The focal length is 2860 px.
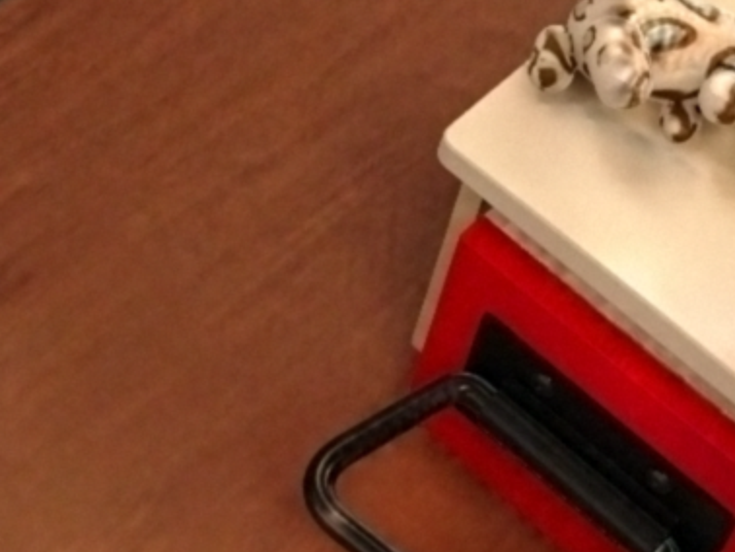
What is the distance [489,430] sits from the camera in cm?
74.6

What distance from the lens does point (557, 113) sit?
0.73 meters

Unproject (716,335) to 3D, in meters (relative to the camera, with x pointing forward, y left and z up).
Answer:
(0.701, -0.086, -0.015)

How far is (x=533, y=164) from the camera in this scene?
2.370 ft

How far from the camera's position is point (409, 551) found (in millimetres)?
770

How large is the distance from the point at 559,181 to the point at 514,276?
2.6 centimetres

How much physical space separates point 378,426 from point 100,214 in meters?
0.12

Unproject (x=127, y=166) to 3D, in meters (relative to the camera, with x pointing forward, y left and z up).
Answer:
(0.828, 0.069, 0.032)

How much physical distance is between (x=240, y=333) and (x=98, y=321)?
1.55 inches

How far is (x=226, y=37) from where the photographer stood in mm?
861

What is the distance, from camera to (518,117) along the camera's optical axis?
0.73 metres

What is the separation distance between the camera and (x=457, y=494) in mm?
783

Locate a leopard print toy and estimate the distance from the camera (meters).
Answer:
[625,51], 0.708 meters

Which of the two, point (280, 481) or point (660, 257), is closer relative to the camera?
point (660, 257)

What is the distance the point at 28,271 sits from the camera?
0.80m

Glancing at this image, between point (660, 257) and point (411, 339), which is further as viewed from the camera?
point (411, 339)

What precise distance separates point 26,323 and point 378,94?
136 mm
